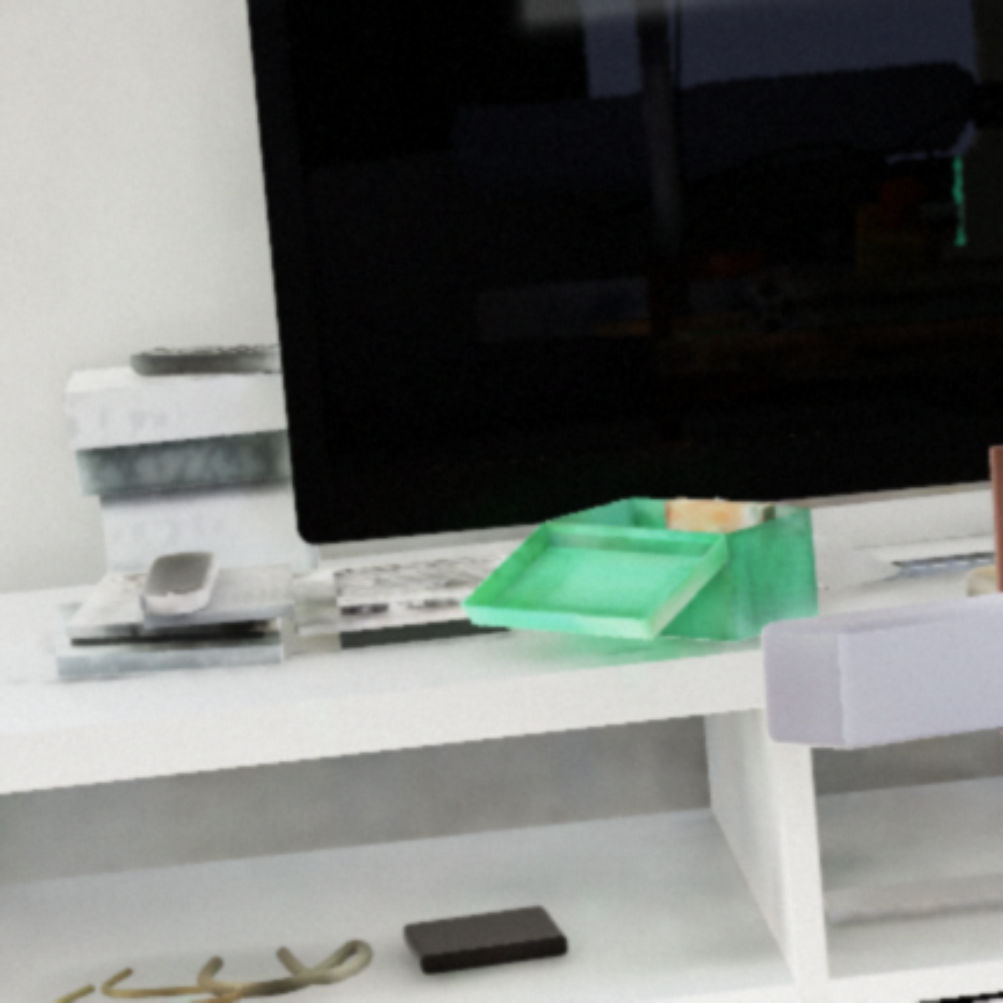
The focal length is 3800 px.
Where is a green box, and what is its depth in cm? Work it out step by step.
Position in the image: (725, 583)
Edge pixels: (501, 562), (817, 576)
Apparent size = √((817 − 501)² + (576 − 562)²) = 316 px
Real size ≈ 18.5 cm
Depth = focal length × real size ÷ apparent size = 3800 × 18.5 ÷ 316 = 222.5 cm
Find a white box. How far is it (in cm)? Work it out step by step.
Position in the image: (100, 414)
Edge pixels: (171, 376), (182, 487)
Apparent size = √((182 − 171)² + (487 − 376)²) = 112 px
Real size ≈ 7.1 cm
Depth = focal length × real size ÷ apparent size = 3800 × 7.1 ÷ 112 = 240.9 cm
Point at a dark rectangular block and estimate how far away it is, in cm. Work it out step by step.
Position in the image: (437, 943)
Edge pixels: (411, 950), (561, 929)
Apparent size = √((561 − 411)² + (950 − 929)²) = 151 px
Real size ≈ 9.1 cm
Depth = focal length × real size ÷ apparent size = 3800 × 9.1 ÷ 151 = 229.0 cm
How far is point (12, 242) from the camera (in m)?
2.519
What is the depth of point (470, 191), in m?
2.351
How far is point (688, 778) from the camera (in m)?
2.624
